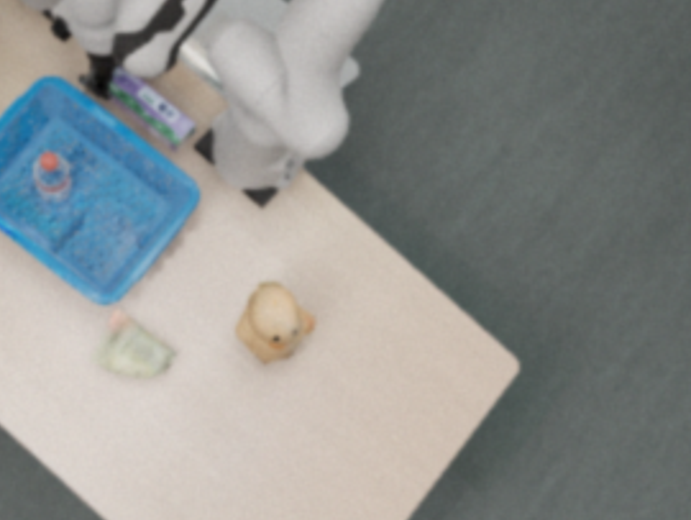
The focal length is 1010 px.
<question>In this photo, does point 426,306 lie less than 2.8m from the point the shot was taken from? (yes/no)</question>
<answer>Yes.</answer>
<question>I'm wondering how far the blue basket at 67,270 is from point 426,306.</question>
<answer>About 0.66m.</answer>
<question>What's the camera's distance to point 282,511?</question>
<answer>About 1.76m.</answer>
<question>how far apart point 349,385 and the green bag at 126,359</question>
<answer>About 0.40m.</answer>
